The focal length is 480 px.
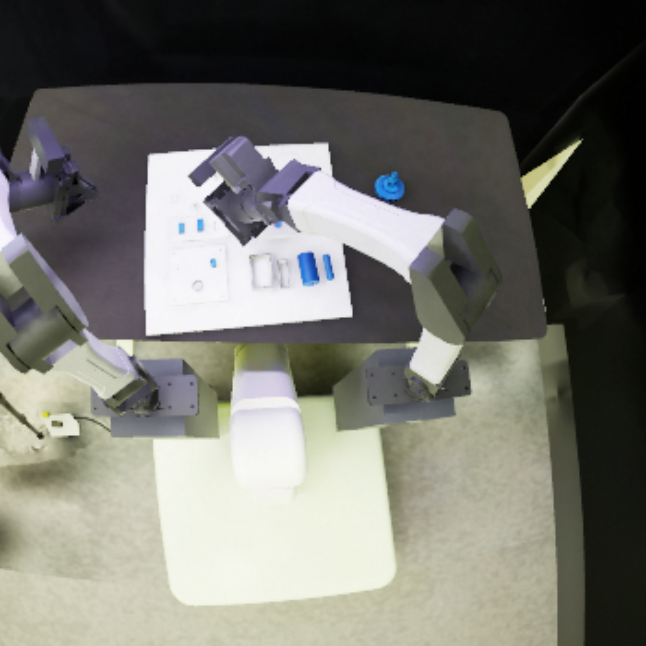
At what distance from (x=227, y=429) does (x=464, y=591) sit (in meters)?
1.175

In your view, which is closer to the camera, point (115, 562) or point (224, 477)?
point (224, 477)

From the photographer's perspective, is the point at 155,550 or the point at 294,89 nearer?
the point at 294,89

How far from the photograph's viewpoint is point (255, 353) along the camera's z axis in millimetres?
1110

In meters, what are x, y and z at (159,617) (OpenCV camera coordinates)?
(-0.648, 1.123, 1.544)

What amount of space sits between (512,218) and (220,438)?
1.029 metres

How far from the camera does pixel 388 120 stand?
102.8 cm

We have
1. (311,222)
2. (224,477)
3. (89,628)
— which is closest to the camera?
(311,222)

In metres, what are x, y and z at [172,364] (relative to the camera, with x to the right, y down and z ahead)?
(-0.273, 0.077, 0.845)

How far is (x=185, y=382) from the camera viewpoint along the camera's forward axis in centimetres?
81.9

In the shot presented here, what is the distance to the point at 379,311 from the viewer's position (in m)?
0.914

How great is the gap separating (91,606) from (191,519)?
74.3 cm

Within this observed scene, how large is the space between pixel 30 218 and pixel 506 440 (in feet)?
6.038

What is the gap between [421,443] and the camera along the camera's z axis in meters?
1.827

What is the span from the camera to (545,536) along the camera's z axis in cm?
178.5

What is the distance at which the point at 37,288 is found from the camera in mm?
412

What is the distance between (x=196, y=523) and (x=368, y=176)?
109.9 cm

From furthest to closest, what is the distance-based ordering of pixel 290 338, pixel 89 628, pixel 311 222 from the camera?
pixel 89 628 → pixel 290 338 → pixel 311 222

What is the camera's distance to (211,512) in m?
1.362

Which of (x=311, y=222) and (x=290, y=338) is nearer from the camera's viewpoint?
(x=311, y=222)

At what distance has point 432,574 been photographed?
5.588 feet

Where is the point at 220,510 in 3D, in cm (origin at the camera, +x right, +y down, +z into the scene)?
(-31.7, 56.6, 136.6)

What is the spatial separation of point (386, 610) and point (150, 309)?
1.500 metres
